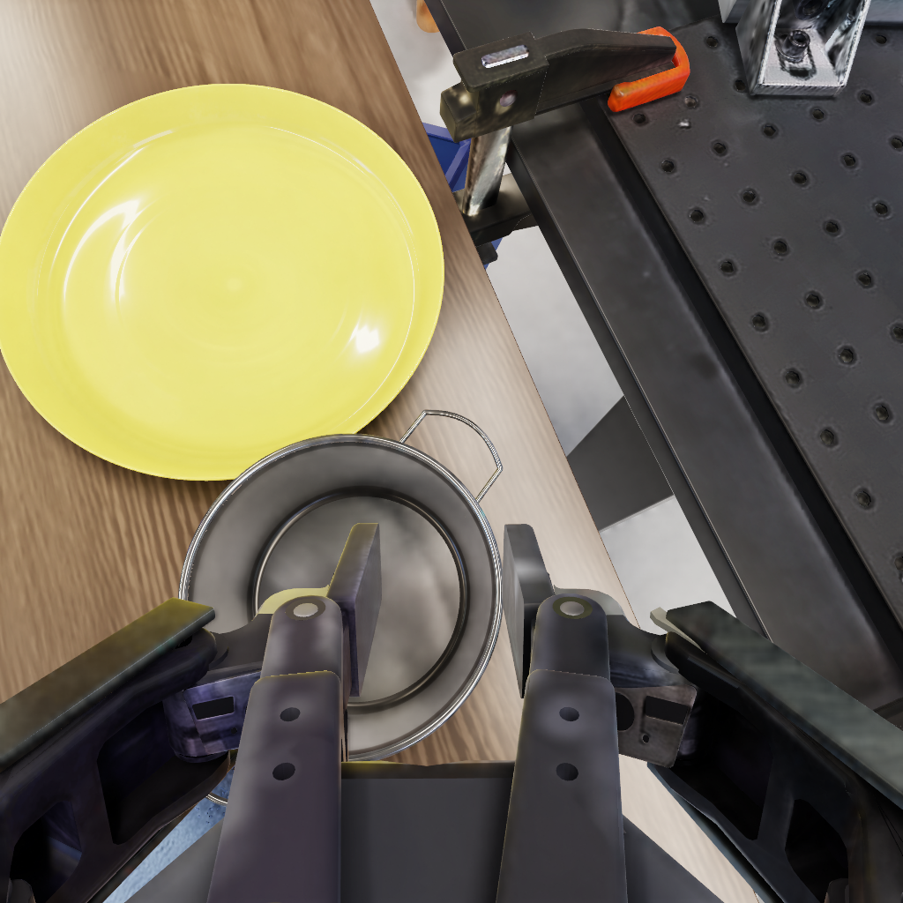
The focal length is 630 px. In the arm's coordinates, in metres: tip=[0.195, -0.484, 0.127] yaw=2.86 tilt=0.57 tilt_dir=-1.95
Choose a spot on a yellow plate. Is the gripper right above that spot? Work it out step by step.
Yellow plate: pixel (213, 205)
Spot straight below the gripper: (430, 582)
Error right in the image ≈ -0.101 m
Error up in the image ≈ 0.168 m
Image right, in the arm's axes = (cos(yaw), sin(yaw)) = (cos(2.86), sin(2.86)) = (-0.961, 0.278)
Image up, in the arm's axes = (-sin(yaw), cos(yaw)) = (-0.278, -0.961)
Move = error right * image right + error up * image up = -0.101 * (-0.961, 0.278) + 0.168 * (-0.278, -0.961) = (0.050, -0.190) m
Goal = tip + move = (0.195, -0.484) + (0.050, -0.190) = (0.245, -0.674) m
Distance to move = sqrt(0.050^2 + (-0.190)^2) = 0.196 m
Lined up (within 0.02 m)? 0.196 >= 0.02, so no
